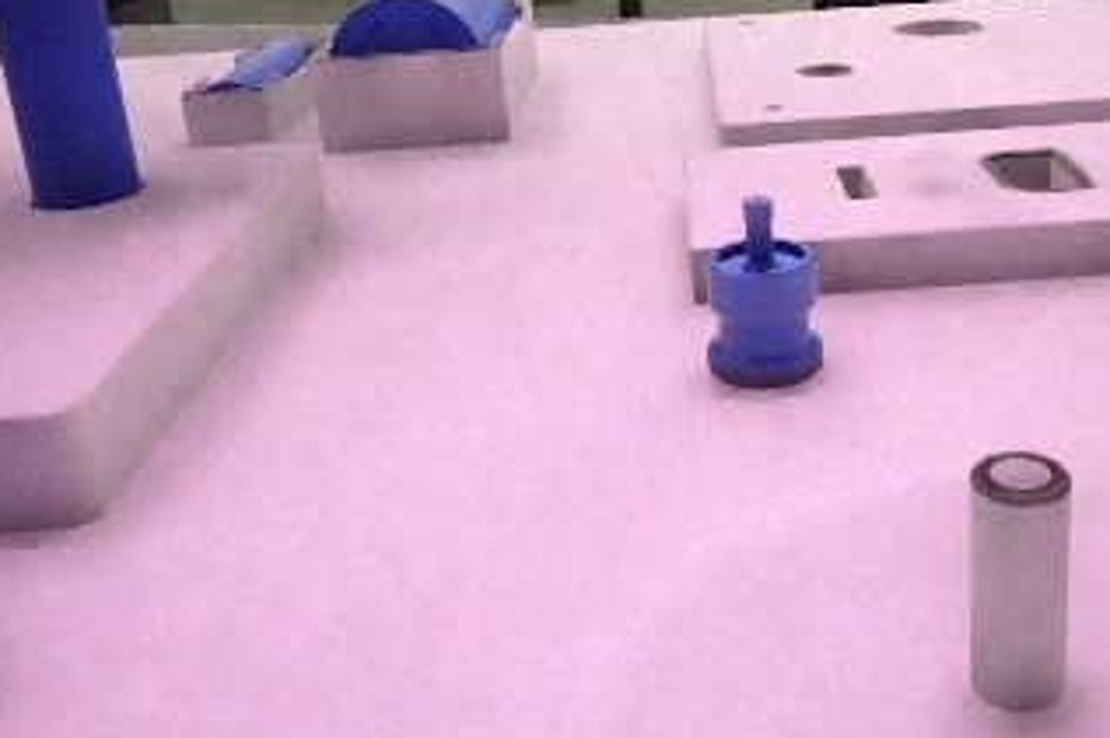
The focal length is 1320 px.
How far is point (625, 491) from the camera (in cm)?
14.0
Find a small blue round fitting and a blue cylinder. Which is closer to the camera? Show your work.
Small blue round fitting: pixel (754, 348), depth ≈ 16.0 cm
Blue cylinder: pixel (96, 155), depth ≈ 20.4 cm
Compare the depths: 16.0 < 20.4
Answer: small blue round fitting
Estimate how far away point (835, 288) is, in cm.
18.7
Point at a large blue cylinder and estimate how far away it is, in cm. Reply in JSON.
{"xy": [425, 5], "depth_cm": 27.0}
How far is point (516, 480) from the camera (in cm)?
14.4
